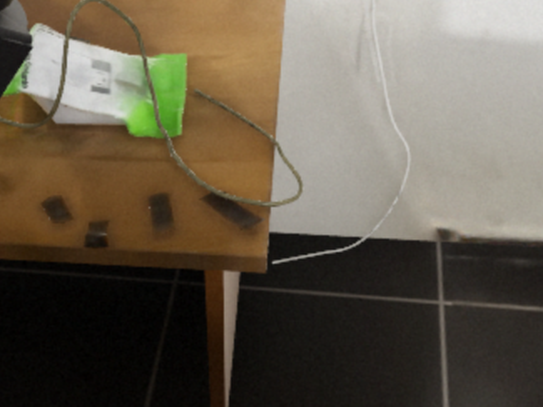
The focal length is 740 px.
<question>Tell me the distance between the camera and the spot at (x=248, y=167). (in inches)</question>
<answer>That's 23.6 inches.</answer>
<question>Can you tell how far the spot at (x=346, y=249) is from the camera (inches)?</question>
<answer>Maybe 45.6 inches.</answer>
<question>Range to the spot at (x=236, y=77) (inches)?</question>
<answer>26.9 inches.</answer>
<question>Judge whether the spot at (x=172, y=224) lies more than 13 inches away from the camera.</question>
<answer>yes</answer>
